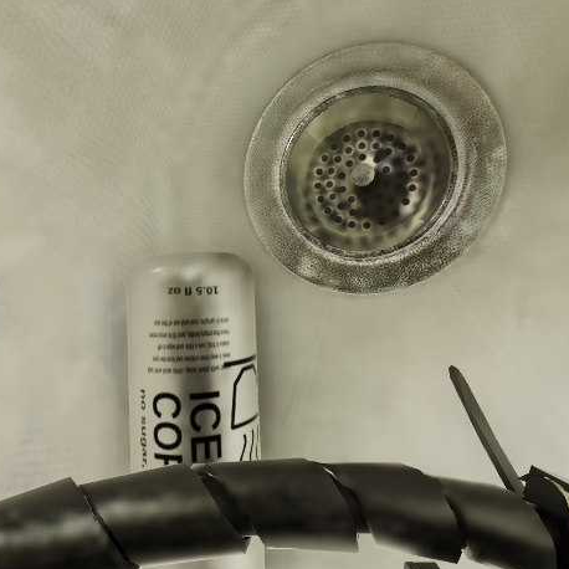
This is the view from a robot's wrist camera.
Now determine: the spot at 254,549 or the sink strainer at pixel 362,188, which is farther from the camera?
the sink strainer at pixel 362,188
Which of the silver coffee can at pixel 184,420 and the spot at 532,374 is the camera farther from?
the spot at 532,374
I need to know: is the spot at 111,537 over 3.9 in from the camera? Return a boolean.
false
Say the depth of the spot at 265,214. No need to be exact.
about 8 in
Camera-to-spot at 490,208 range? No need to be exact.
about 7 in
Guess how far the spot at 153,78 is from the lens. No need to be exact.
about 7 in
